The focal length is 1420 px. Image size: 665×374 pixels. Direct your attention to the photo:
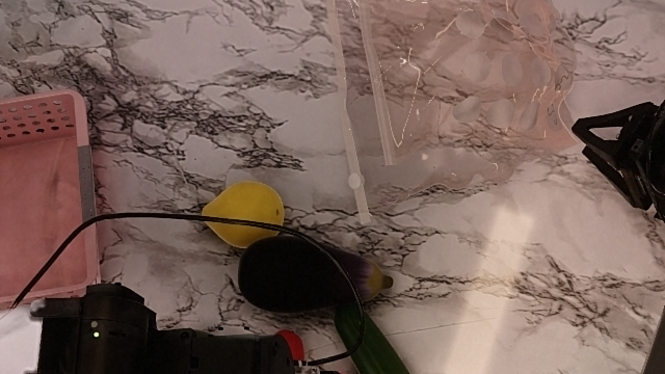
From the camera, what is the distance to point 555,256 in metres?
1.356

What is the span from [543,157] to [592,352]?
0.668 feet

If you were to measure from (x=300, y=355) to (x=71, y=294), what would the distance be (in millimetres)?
220

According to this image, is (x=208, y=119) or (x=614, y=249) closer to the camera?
(x=614, y=249)

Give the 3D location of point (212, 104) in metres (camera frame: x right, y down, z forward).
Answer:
(-0.123, -0.084, 1.450)

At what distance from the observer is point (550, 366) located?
1.313 metres

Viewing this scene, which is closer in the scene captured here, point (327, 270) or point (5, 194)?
point (327, 270)

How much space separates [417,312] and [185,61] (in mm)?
364

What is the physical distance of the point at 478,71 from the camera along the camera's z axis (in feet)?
4.125

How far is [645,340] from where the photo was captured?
1317 millimetres

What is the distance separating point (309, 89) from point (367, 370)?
0.314 metres

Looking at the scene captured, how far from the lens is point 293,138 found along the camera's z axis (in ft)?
4.683

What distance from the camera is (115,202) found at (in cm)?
141.4

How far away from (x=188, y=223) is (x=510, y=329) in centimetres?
33.1

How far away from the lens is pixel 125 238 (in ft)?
4.584

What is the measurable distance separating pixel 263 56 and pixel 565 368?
1.463 ft

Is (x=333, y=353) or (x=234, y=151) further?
(x=234, y=151)

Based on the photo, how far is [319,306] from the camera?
1.323m

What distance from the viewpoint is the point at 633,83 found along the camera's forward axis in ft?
4.673

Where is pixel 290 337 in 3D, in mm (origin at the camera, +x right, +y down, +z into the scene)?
(-39, 138, 1304)

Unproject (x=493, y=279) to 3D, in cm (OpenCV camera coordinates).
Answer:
(15.3, 8.9, 135.1)
